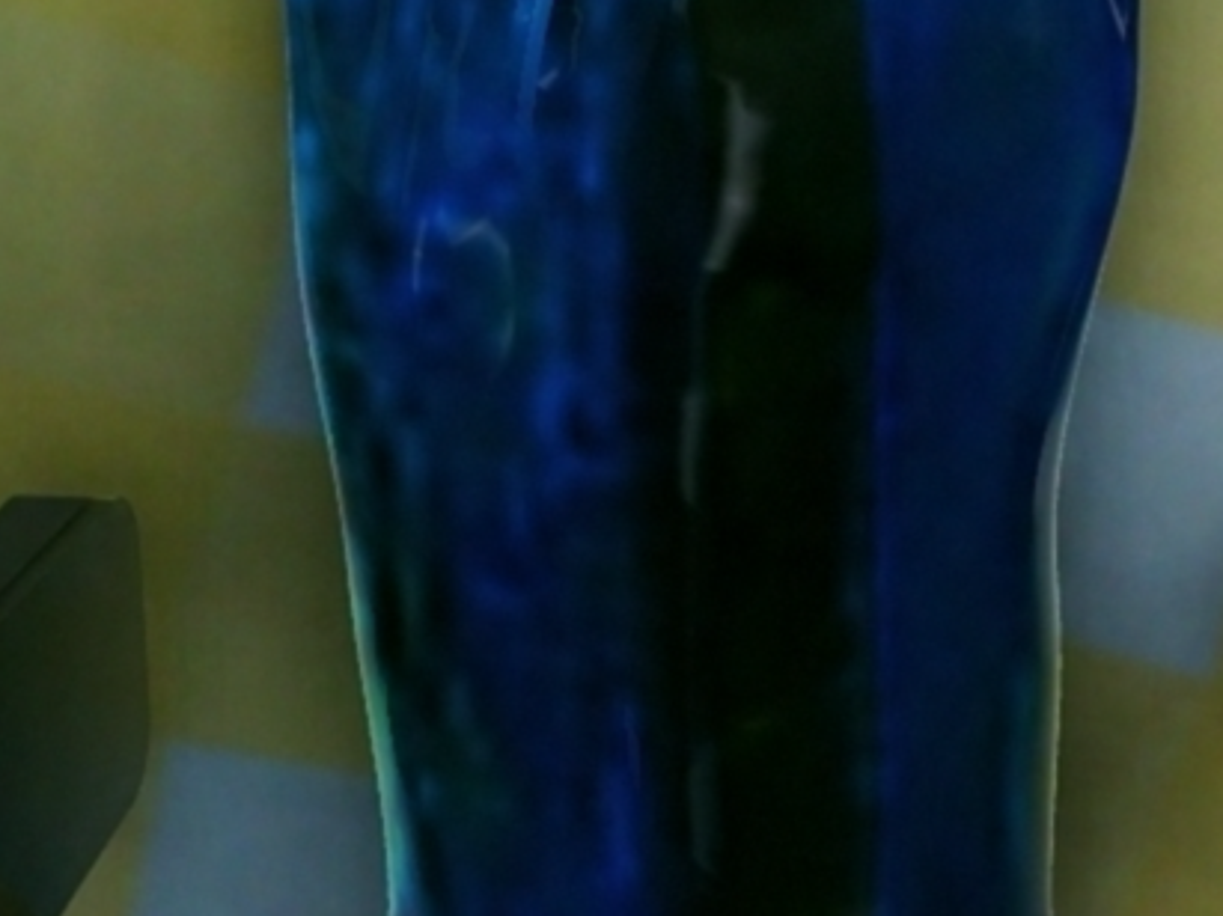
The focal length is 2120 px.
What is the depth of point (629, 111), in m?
0.13
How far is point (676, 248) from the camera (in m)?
0.13
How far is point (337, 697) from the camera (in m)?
0.17
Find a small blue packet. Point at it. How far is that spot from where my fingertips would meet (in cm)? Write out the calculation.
Where the fingertips would meet: pixel (767, 610), depth: about 15.2 cm
Small blue packet: pixel (867, 156), depth: about 12.8 cm
Ahead = object depth - fingertip depth = 12.8 - 15.2 = -2.4 cm
Right of the fingertips: about 0.7 cm
Down from the fingertips: about -3.1 cm
Straight-line distance = sqrt(ahead^2 + right^2 + down^2) = sqrt((-2.4)^2 + 0.7^2 + (-3.1)^2) = 4.0 cm
